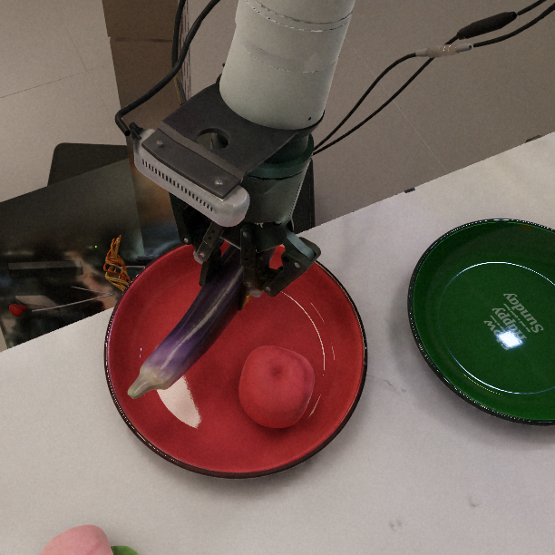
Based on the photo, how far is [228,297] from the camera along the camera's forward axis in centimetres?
61.2

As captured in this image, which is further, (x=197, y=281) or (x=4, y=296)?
(x=4, y=296)

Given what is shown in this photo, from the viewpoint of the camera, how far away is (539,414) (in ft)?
2.18

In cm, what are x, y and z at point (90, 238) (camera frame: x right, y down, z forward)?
(-31.9, -6.7, 117.6)

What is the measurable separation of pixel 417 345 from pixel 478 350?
0.07m

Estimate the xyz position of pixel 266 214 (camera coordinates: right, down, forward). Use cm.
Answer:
(-0.9, -4.7, 52.6)

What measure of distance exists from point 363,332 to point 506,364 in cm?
15.2

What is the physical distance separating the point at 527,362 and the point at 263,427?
0.890ft

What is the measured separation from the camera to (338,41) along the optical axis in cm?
43.4

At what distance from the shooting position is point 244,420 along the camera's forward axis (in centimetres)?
65.1

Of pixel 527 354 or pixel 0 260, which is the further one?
pixel 0 260

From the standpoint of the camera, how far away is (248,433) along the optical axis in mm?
647

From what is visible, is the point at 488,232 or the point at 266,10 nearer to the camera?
the point at 266,10

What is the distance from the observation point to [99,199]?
3.983 ft

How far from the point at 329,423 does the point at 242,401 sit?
0.08 metres

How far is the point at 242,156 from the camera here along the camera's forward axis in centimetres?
43.8

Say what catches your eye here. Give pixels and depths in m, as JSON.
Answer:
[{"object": "purple eggplant", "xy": [223, 281], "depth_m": 0.621}, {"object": "red apple", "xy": [267, 400], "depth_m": 0.597}, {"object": "green plate", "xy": [520, 308], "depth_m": 0.733}]

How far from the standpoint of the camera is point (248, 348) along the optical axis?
2.241ft
